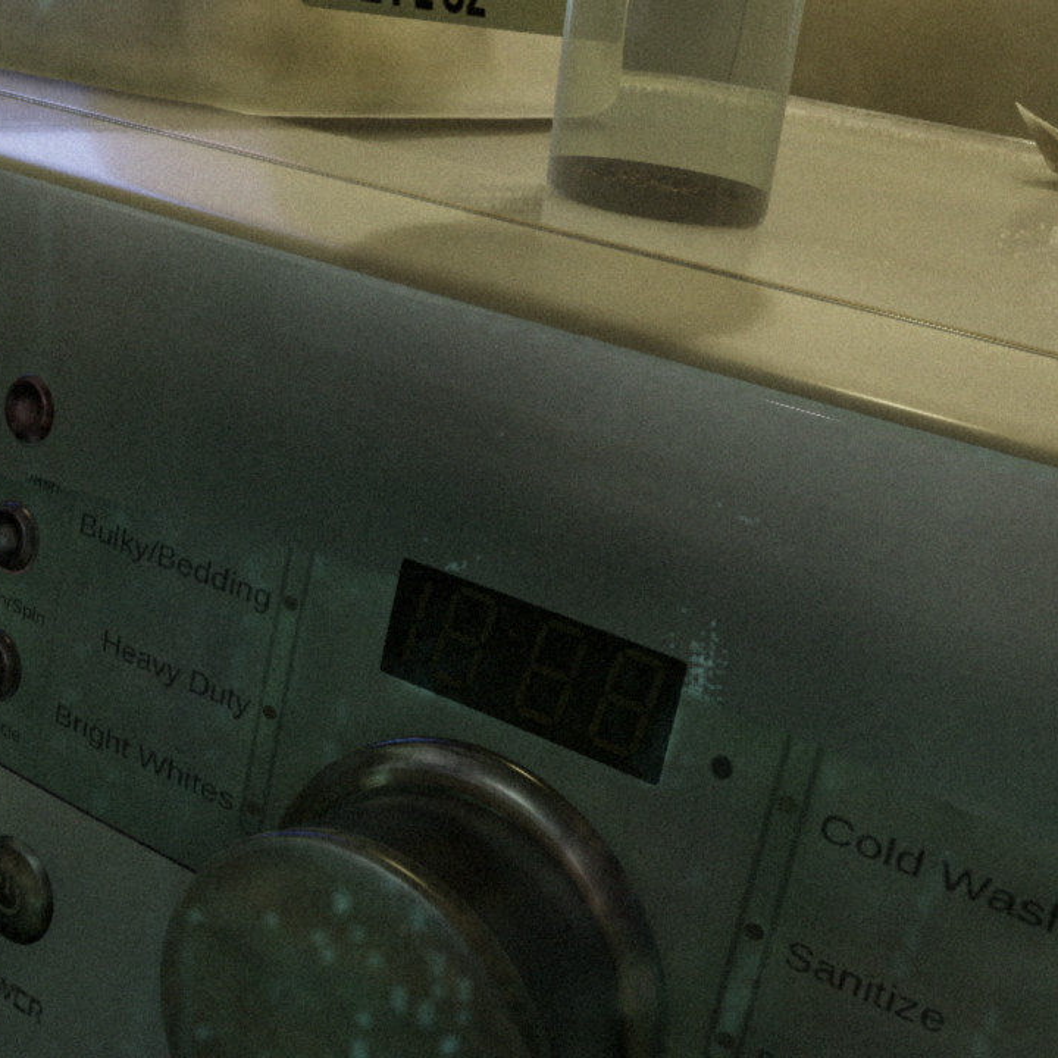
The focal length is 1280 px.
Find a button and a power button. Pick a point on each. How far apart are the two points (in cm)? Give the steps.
Button: pixel (8, 520), depth: about 18.8 cm
Power button: pixel (22, 902), depth: about 19.3 cm
Offset in the image plane: about 5.8 cm
Depth offset = 19.3 - 18.8 = 0.5 cm
Distance = sqrt(offset in the image plane^2 + depth offset^2) = sqrt(5.8^2 + 0.5^2) = 5.8 cm
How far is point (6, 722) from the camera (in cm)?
19.3
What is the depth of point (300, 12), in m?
0.277
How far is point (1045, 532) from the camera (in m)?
0.127
